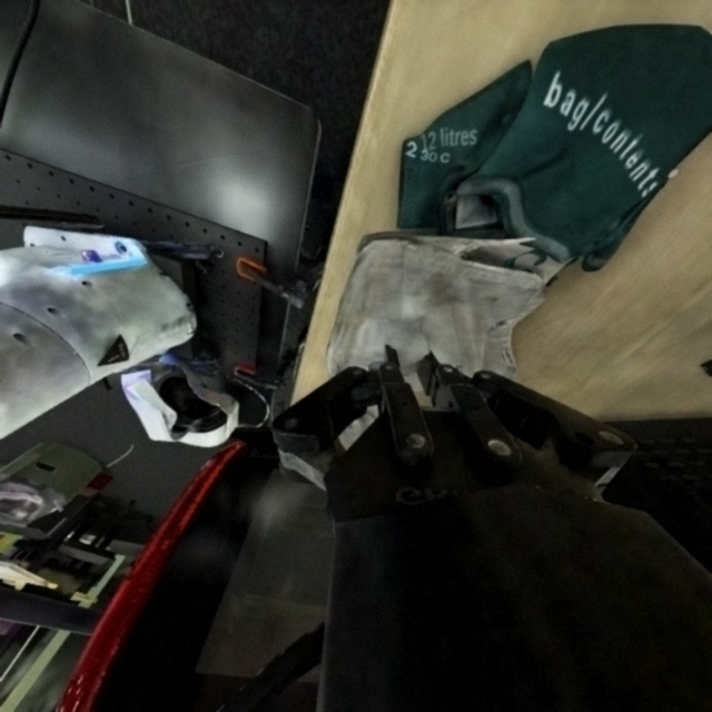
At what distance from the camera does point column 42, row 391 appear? That's 19.4 centimetres.
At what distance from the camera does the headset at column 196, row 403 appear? That's 49.4 centimetres.
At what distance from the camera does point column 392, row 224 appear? That's 20.2 centimetres.
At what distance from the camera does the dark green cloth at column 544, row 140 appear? That's 12.5 centimetres.
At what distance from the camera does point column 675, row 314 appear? That's 22.7 centimetres.
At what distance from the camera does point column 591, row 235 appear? That's 15.0 centimetres.
